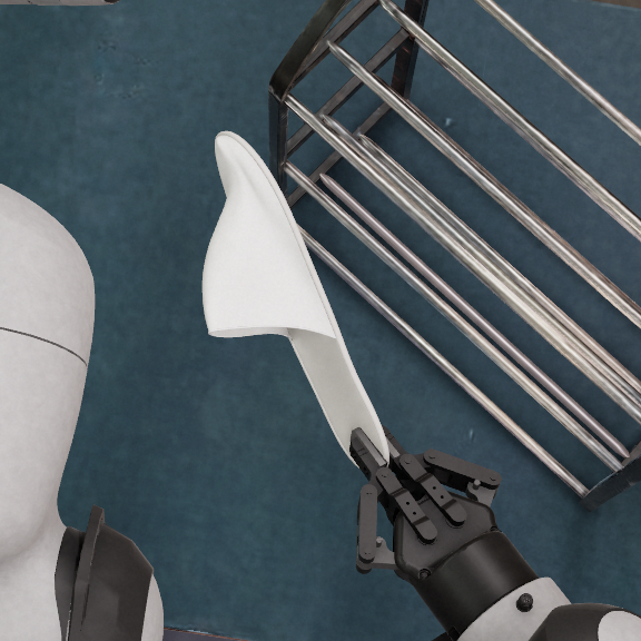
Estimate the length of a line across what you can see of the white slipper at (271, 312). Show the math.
True size: about 8.3 cm
Endpoints: (216, 336), (323, 291)
Size in the image = sqrt((323 - 216)^2 + (336 - 291)^2) = 116 px
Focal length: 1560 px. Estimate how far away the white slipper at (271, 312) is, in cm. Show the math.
Distance from the camera = focal length * true size / size in the image = 1560 * 8.3 / 116 = 111.6 cm
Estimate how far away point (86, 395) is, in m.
1.521
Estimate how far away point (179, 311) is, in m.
1.544
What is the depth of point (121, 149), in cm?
158.0
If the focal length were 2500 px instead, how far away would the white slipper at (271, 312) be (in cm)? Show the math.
Distance from the camera = focal length * true size / size in the image = 2500 * 8.3 / 116 = 178.9 cm
